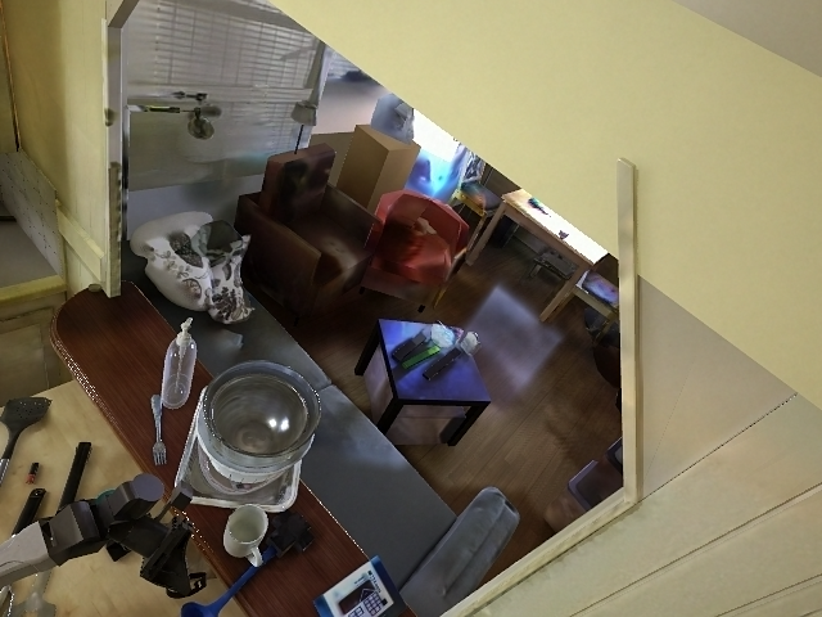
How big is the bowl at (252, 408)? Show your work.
Physical span ≈ 21.4 cm
Edges: (209, 414), (307, 414)
Span in pixels = 307 - 209 = 98 px
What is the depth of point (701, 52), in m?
0.399
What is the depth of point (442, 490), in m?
2.633
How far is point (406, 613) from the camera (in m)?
1.094
